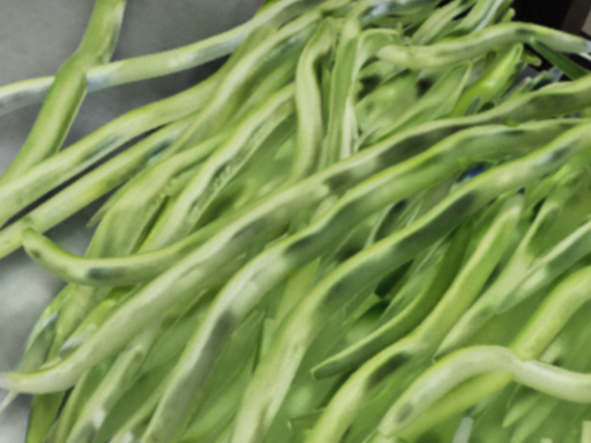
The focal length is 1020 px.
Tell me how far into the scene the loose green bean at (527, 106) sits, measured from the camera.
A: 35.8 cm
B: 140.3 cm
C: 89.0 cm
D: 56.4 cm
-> A
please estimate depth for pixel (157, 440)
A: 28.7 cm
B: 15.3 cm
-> A
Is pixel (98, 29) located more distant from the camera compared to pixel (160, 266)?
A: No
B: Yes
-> B
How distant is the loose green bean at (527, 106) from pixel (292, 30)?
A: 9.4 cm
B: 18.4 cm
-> A
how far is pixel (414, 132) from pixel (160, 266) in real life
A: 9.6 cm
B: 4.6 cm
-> A
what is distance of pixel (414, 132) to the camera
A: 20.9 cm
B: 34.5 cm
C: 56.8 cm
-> B
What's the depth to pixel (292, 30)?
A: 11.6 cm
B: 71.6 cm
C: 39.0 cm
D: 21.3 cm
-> C
